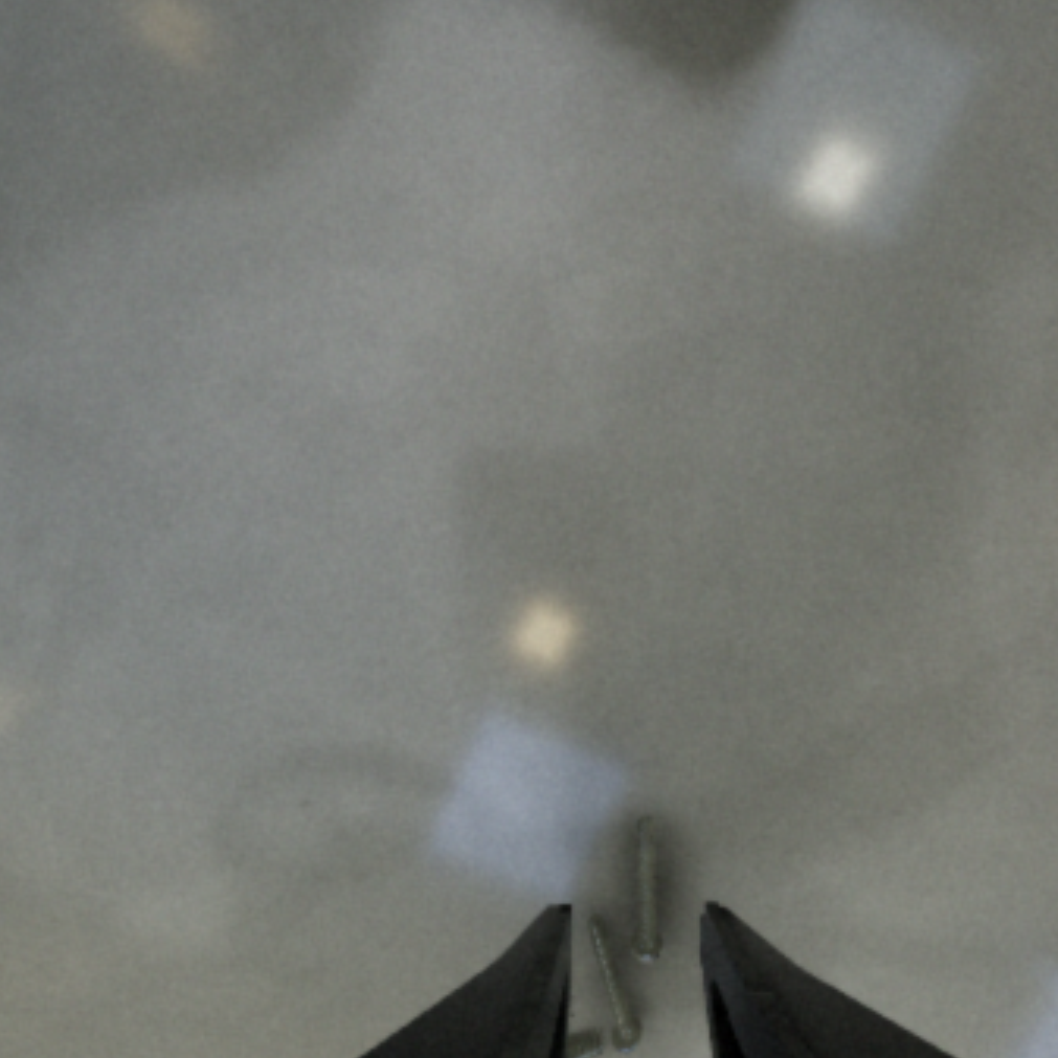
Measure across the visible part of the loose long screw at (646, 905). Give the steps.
Physical span ≈ 3.4 cm
Edges: (646, 816), (646, 963)
Apparent span = 963 - 816 = 147 px
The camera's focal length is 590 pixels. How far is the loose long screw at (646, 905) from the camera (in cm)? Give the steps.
Distance from the camera = focal length × physical span / apparent span = 590 × 3.4 / 147 = 13.6 cm
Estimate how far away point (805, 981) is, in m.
0.09
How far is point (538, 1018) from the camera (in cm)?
7.6
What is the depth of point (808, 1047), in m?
0.07
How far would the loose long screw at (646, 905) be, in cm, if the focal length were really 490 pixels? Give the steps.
Distance from the camera = focal length × physical span / apparent span = 490 × 3.4 / 147 = 11.3 cm
